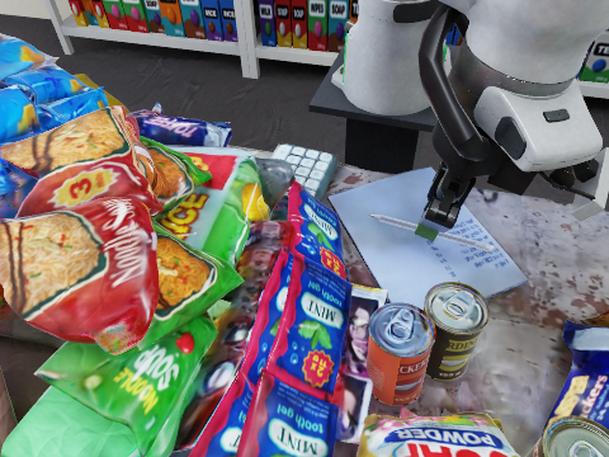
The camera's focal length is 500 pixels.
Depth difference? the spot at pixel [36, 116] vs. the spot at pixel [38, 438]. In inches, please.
5.3 inches.

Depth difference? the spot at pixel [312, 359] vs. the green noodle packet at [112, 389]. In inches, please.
3.9 inches.

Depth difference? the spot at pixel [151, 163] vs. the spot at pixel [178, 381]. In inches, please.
4.2 inches.

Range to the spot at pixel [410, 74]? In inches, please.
27.6 inches.

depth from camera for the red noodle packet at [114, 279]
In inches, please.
13.6 inches.

